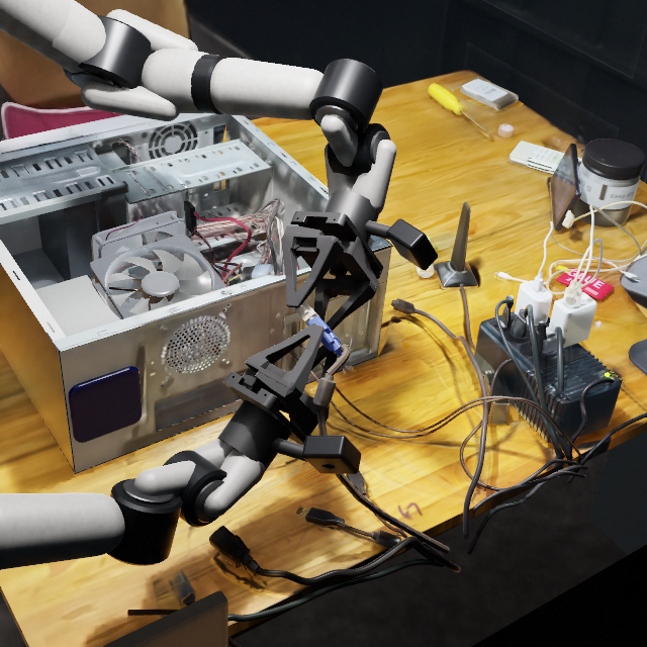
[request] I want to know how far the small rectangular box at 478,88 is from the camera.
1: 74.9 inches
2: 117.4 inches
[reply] 1
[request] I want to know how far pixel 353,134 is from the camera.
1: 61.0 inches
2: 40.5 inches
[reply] 2
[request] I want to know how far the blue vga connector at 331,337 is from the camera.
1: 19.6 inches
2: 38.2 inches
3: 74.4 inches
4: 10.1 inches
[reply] 2
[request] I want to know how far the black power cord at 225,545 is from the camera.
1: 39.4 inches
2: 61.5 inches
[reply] 1
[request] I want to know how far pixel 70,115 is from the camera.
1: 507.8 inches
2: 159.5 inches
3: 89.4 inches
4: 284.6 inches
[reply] 3
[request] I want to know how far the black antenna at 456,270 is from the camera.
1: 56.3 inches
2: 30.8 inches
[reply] 1
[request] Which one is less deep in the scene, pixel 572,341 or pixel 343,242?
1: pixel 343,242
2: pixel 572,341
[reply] 1
